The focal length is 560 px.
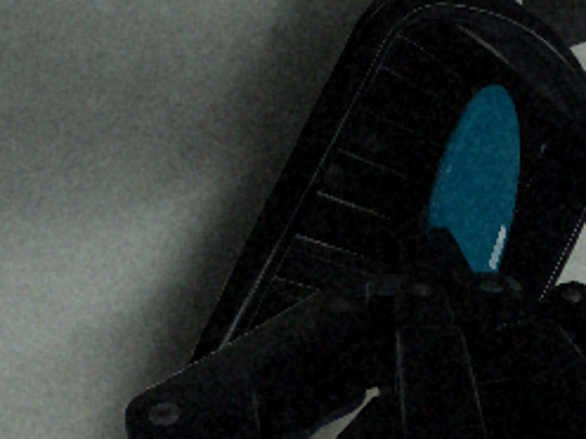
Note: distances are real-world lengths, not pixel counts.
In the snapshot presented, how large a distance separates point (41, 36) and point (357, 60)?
0.301ft

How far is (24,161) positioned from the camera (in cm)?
15.4

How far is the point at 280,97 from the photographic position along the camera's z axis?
18.1cm

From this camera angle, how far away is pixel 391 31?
156 millimetres

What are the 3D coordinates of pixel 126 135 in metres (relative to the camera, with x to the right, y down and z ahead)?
(-0.051, -0.025, 0.164)

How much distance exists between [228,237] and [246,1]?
0.08 metres

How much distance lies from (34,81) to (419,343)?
125 mm

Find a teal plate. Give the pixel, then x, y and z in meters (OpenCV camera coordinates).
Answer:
(473, 152), at (0.066, -0.024, 0.196)

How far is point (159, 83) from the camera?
163mm

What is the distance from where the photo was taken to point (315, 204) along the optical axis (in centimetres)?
19.6

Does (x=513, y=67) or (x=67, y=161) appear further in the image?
(x=513, y=67)

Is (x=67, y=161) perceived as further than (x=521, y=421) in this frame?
Yes

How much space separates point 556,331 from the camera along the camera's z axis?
0.10 m

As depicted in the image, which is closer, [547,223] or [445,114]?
[445,114]

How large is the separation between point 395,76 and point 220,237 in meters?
0.08

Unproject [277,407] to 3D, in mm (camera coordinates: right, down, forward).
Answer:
(-3, 37, 107)

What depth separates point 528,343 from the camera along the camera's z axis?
94mm

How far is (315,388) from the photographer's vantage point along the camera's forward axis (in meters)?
0.13
